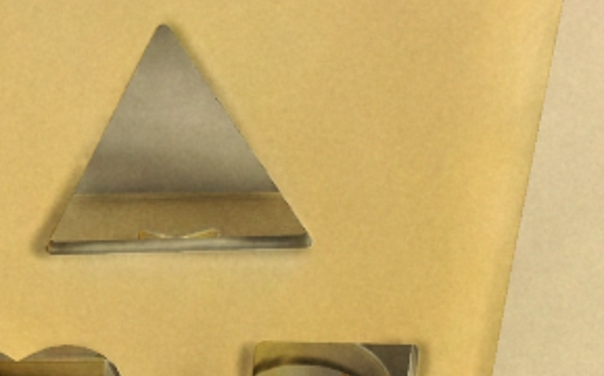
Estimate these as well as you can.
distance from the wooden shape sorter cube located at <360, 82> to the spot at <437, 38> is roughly 0.014 metres
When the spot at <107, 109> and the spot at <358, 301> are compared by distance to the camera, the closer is the spot at <107, 109>.
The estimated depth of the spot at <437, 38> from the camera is 0.147 metres.
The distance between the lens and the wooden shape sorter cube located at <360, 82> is 0.149 metres.
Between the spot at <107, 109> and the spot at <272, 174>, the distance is 0.030 metres.
